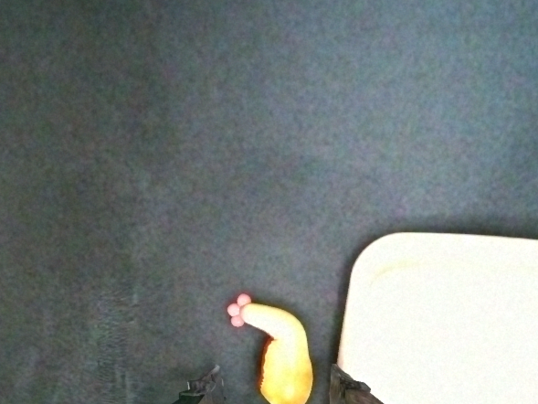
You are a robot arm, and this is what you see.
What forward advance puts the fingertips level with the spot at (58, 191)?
0.010m.
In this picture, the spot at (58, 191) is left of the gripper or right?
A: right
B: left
B
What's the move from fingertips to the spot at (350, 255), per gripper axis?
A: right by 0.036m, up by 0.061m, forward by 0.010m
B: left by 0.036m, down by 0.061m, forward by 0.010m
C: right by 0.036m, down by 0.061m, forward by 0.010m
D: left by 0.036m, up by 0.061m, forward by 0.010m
A
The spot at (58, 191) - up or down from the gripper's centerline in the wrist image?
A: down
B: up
B
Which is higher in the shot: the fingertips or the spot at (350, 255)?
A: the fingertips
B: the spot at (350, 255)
B
